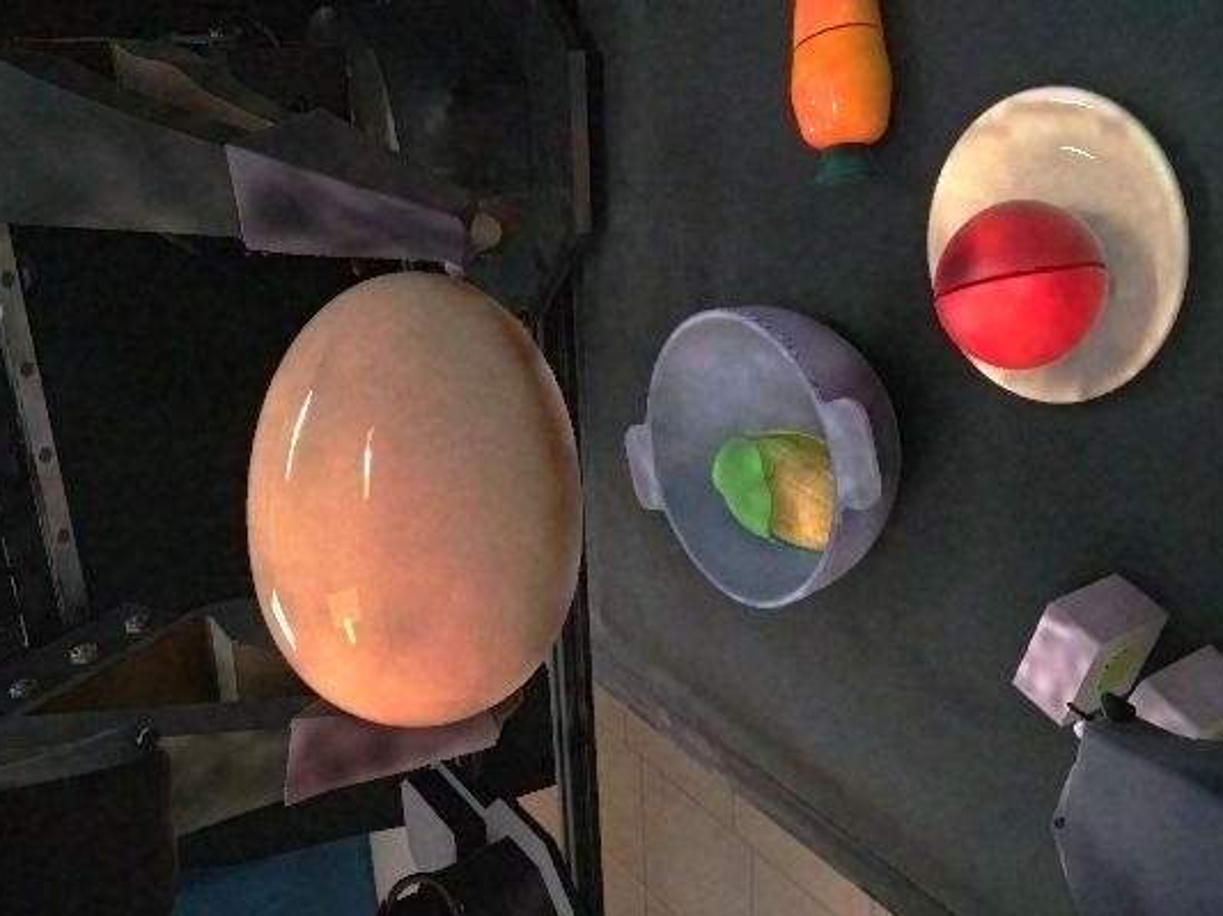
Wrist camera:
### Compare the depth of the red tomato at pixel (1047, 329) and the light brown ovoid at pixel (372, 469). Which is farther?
red tomato

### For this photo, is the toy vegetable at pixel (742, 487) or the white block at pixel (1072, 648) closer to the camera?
white block

